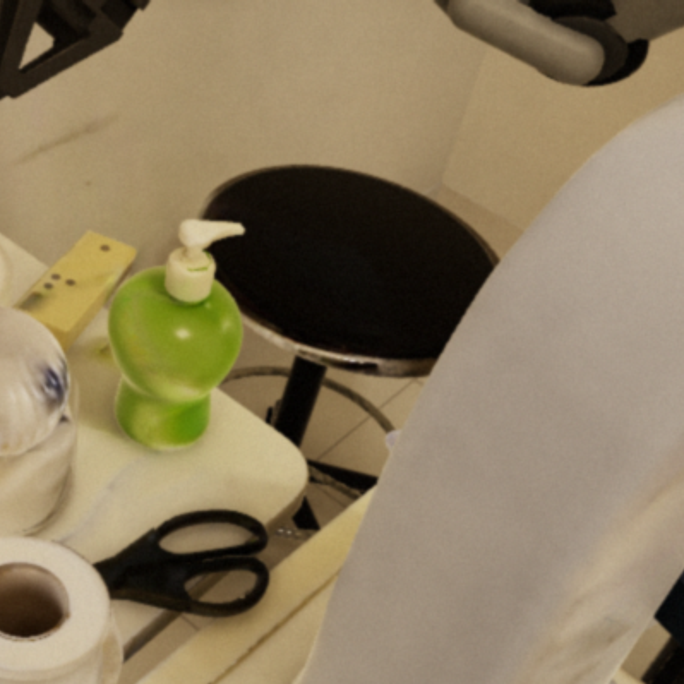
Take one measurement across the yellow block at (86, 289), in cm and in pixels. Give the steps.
Actual size: about 4.5 cm
Endpoints: (55, 262), (104, 305)
Size in the image = sqrt((104 - 55)^2 + (305 - 262)^2) = 65 px
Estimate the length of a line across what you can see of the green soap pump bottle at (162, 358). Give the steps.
Actual size: about 7.1 cm
Endpoints: (110, 345), (226, 374)
Size in the image = sqrt((226 - 110)^2 + (374 - 345)^2) = 120 px
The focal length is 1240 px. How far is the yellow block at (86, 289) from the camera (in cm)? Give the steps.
Distance from the camera = focal length * actual size / size in the image = 1240 * 4.5 / 65 = 85.8 cm
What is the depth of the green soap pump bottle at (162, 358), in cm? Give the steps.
Distance from the camera = focal length * actual size / size in the image = 1240 * 7.1 / 120 = 73.4 cm
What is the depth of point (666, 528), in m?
0.45
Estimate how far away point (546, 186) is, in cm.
239.3
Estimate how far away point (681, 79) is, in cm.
214.3
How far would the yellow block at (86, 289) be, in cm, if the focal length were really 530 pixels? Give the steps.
Distance from the camera = focal length * actual size / size in the image = 530 * 4.5 / 65 = 36.7 cm
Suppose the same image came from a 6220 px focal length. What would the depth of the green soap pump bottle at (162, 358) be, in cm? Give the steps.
Distance from the camera = focal length * actual size / size in the image = 6220 * 7.1 / 120 = 368.0 cm
